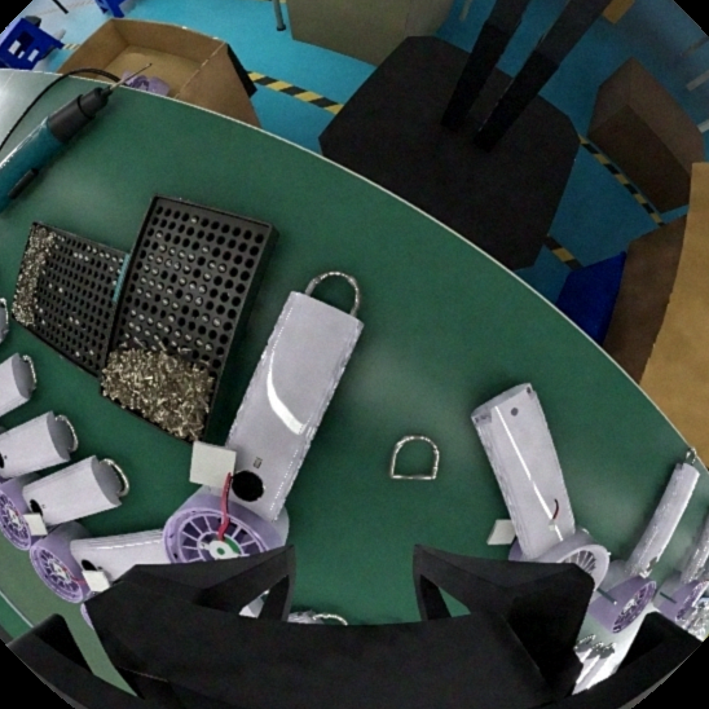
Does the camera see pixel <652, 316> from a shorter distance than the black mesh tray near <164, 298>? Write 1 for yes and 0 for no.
0
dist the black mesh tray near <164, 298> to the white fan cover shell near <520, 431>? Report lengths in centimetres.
21.4 centimetres
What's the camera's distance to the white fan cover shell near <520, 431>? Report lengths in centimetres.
15.6 centimetres
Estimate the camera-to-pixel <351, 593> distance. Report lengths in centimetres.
19.6 centimetres
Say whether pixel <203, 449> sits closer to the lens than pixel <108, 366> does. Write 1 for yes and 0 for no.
1
